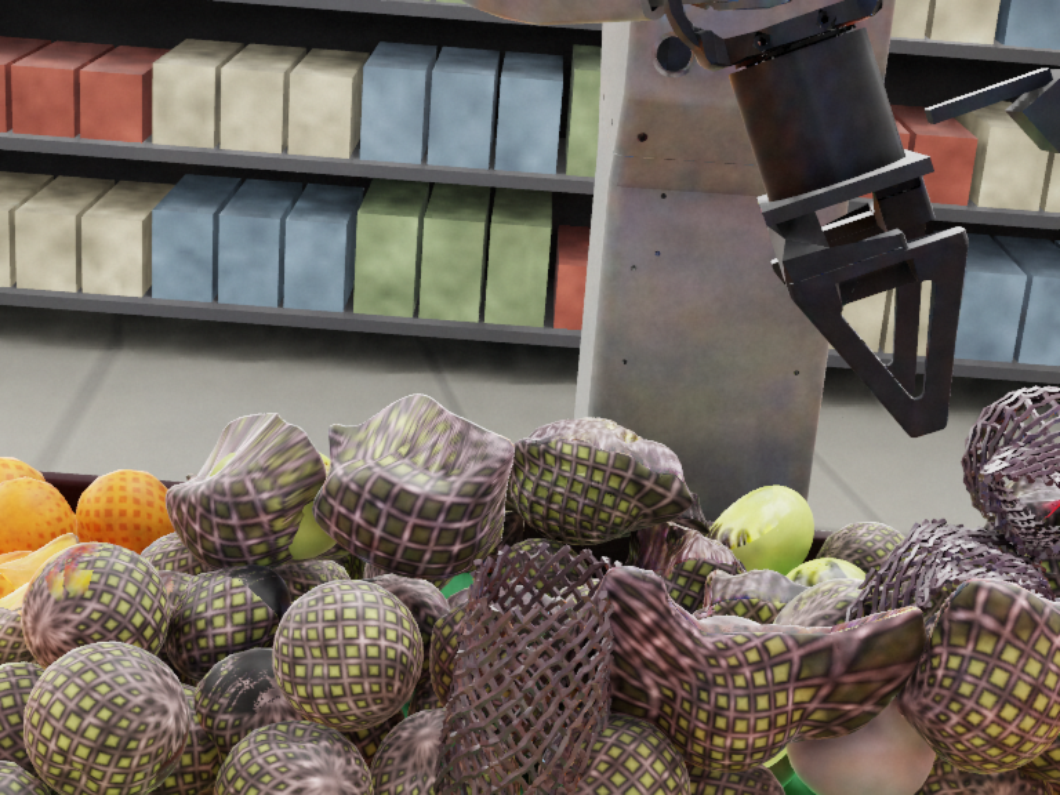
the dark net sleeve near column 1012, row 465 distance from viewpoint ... 86.6cm
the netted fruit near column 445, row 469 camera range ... 87.2cm
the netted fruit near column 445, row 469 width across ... 9.0cm
